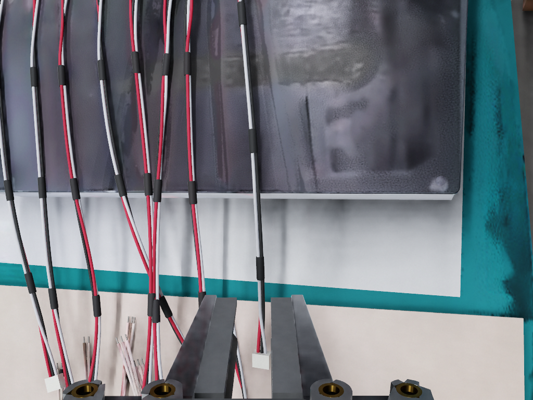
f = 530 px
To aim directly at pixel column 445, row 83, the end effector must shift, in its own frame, up.
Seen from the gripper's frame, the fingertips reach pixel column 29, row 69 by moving 101 mm to the left, 92 mm up and 64 mm forward.
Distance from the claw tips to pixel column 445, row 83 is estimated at 110 mm.
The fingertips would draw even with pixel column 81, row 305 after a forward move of 54 mm.
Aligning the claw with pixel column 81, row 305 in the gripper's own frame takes 83 mm to the left and 17 mm down.
